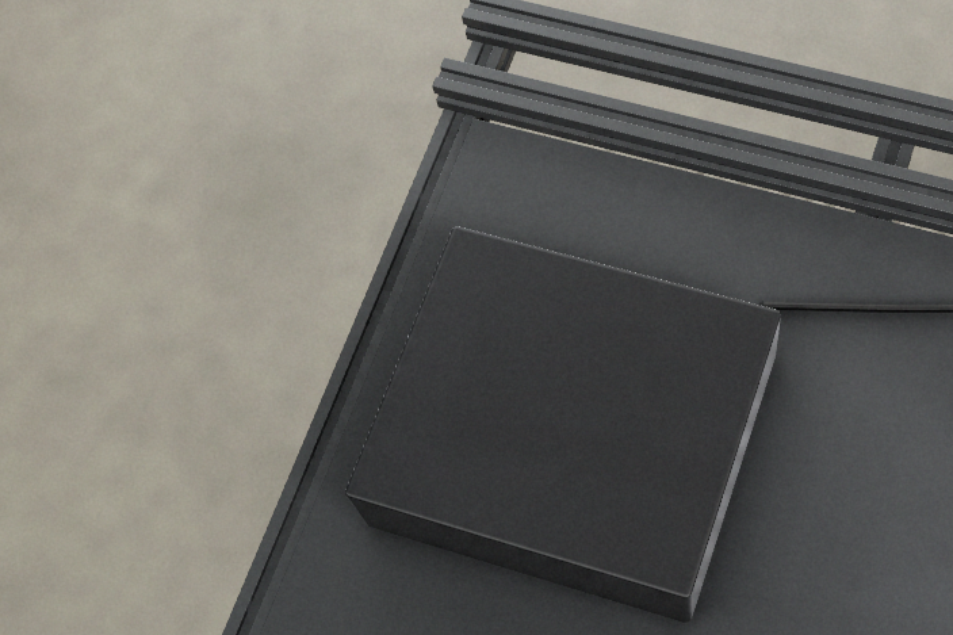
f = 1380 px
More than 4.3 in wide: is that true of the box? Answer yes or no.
yes
